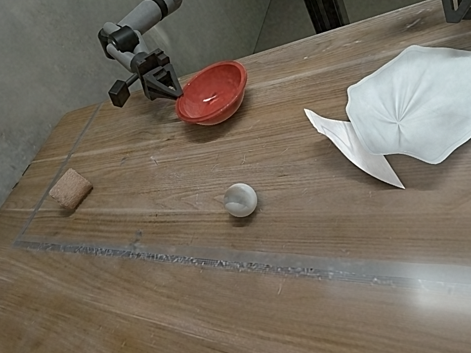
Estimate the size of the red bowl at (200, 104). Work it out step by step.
Physical size ≈ 15.3 cm
Edges: (182, 120), (245, 69)
Apparent size = √((245 − 182)² + (120 − 69)²) = 81 px
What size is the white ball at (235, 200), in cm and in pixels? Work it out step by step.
Physical size ≈ 4.7 cm
Edges: (223, 200), (257, 200)
Apparent size = 257 − 223 = 34 px
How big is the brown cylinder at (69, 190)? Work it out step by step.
Physical size ≈ 7.6 cm
Edges: (58, 203), (82, 176)
Apparent size = √((82 − 58)² + (203 − 176)²) = 36 px
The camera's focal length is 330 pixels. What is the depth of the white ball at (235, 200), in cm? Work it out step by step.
Distance from the camera = focal length × physical size / apparent size = 330 × 4.7 / 34 = 45.6 cm
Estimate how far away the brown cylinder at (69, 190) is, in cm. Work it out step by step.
Distance from the camera = focal length × physical size / apparent size = 330 × 7.6 / 36 = 69.7 cm
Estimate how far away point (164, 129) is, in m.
0.751
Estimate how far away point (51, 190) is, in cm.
72.9
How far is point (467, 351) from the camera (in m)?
0.278
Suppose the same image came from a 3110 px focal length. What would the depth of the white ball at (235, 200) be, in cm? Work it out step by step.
Distance from the camera = focal length × physical size / apparent size = 3110 × 4.7 / 34 = 429.9 cm
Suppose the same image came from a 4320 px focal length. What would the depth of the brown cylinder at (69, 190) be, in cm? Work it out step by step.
Distance from the camera = focal length × physical size / apparent size = 4320 × 7.6 / 36 = 912.0 cm
